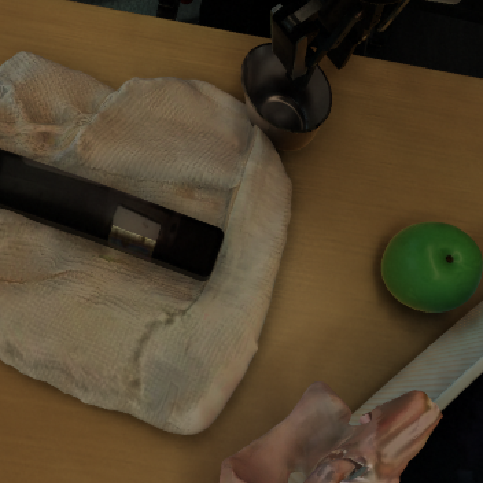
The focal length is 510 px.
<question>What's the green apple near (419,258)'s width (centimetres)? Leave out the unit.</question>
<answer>7.9</answer>
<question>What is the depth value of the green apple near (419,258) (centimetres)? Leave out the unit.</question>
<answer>40.7</answer>
